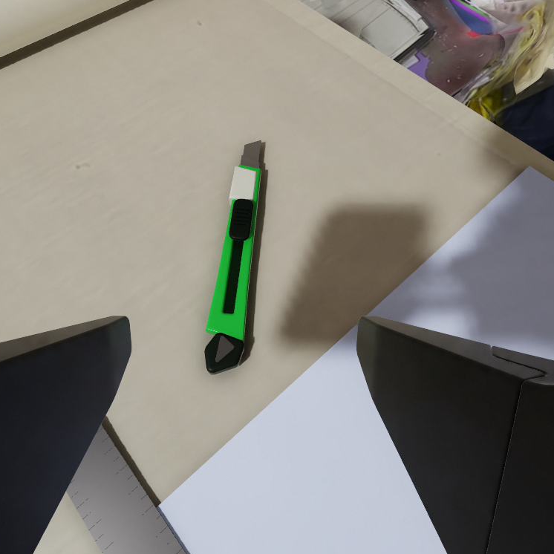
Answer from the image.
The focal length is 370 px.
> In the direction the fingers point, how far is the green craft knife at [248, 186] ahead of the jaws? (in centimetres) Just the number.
13.8
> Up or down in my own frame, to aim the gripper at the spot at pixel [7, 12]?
up
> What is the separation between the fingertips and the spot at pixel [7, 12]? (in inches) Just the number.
12.1
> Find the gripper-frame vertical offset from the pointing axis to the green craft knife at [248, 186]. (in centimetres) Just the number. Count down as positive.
-3.9
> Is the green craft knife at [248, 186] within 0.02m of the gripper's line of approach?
No
